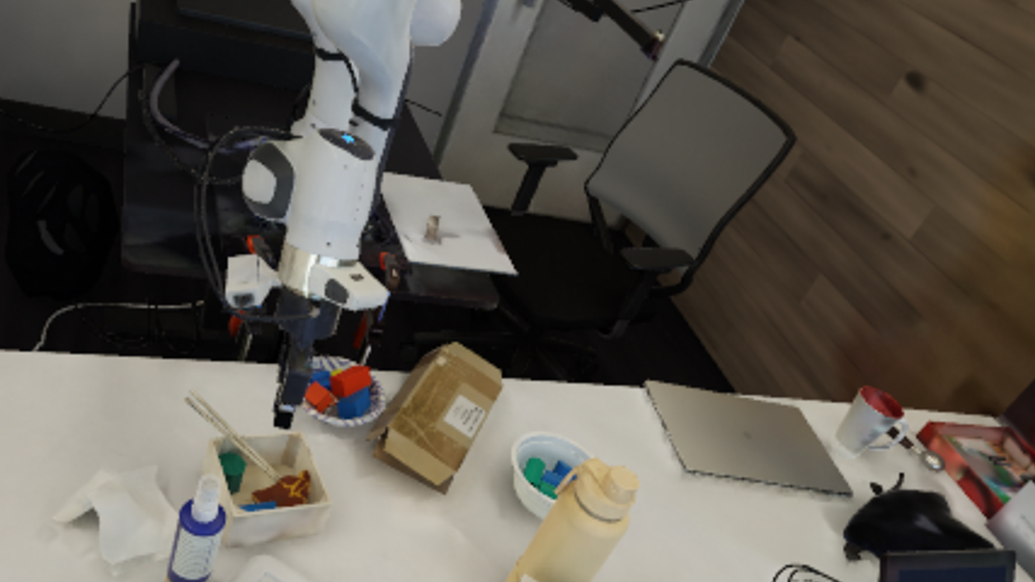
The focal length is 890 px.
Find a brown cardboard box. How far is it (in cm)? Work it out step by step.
Pixel: (439, 384)
Opposite edges: (397, 390), (477, 434)
Size in pixels = √((477 − 397)² + (434 − 390)²) = 91 px
Physical size ≈ 14.4 cm
Depth = focal length × physical size / size in pixels = 890 × 14.4 / 91 = 140.8 cm
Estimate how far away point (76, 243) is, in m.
2.357
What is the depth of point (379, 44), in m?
0.969
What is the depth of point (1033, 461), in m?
1.851
